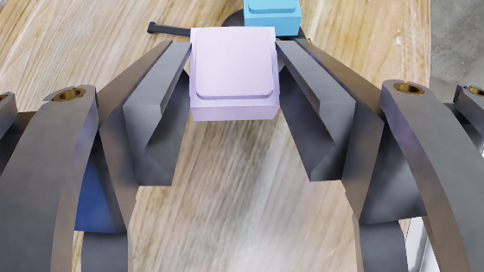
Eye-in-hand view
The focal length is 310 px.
Query: Side of the black tape measure near 179,32 with respect to the end effector: left or right?
Result: Pretty sure it's left.
Query: How far must the end effector move forward until its tips are level with the black tape measure near 179,32, in mm?
Result: Around 133 mm to go.
